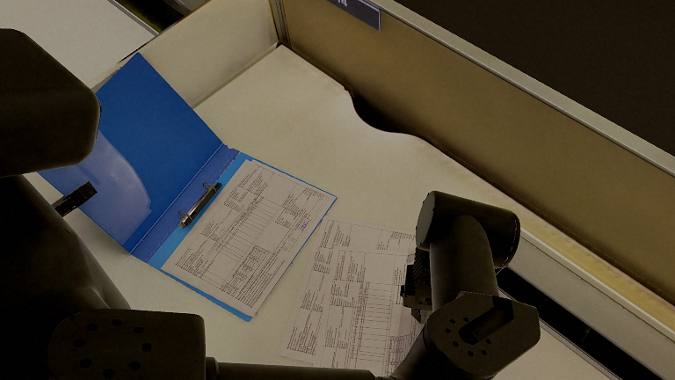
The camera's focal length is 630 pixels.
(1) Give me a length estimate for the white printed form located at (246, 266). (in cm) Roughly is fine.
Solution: 29
